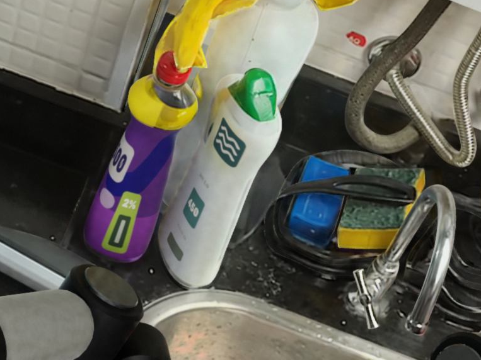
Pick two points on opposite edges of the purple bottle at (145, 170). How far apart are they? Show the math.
Physical size ≈ 5.5 cm
Endpoints: (111, 159), (167, 178)
Size in the image = √((167 - 111)² + (178 - 159)²) = 59 px
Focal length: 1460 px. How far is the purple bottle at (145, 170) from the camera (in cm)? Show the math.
Depth = focal length × physical size / size in the image = 1460 × 5.5 / 59 = 136.1 cm
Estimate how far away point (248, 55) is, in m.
1.33
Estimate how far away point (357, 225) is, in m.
1.47
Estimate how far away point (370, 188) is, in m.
1.49
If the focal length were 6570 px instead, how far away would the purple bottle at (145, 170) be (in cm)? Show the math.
Depth = focal length × physical size / size in the image = 6570 × 5.5 / 59 = 612.5 cm
